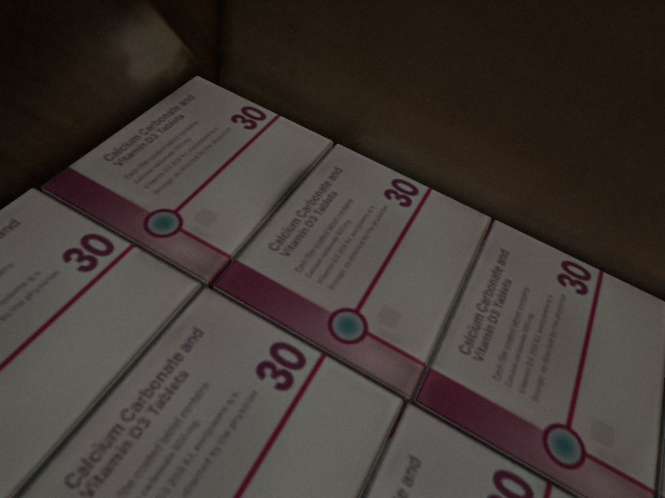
Of the spot at (299, 464) and the spot at (383, 314), the one in front from the camera's view is the spot at (299, 464).
As for the spot at (133, 466) and the spot at (358, 281), the farther away is the spot at (358, 281).
From the look of it, the spot at (486, 106) is 5.0 inches from the camera.
